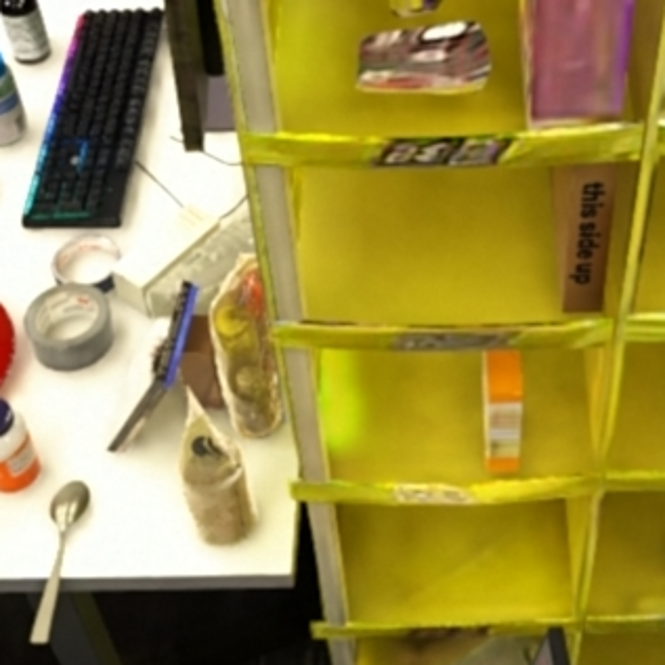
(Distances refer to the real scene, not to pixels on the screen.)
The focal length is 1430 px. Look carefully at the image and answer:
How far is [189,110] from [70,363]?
33.8cm

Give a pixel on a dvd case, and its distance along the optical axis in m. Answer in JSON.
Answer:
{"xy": [147, 387], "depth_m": 1.584}

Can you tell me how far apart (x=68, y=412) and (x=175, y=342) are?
0.213 metres

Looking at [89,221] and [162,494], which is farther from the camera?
[89,221]

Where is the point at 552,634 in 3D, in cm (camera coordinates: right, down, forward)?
(15.4, 21.0, 100.9)

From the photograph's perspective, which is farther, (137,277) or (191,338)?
(137,277)

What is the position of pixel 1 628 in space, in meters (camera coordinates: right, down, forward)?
(-0.490, 0.437, 2.227)

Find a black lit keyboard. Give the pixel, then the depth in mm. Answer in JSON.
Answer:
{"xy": [112, 108], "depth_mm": 2028}

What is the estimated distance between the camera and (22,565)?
63.52 inches

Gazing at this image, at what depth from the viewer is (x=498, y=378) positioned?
52.68 inches

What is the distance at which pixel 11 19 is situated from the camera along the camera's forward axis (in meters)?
2.071

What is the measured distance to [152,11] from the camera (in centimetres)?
215.1

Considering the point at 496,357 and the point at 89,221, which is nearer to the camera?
the point at 496,357

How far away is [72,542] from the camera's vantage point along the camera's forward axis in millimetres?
1626

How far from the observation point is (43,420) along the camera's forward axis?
1733mm

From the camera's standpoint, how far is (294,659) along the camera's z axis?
2321 mm

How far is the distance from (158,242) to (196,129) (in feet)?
0.493

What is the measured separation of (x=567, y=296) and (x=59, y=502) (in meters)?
0.690

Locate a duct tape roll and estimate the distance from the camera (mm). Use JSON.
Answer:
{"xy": [82, 301], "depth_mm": 1807}

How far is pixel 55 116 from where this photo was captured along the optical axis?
202.3 cm
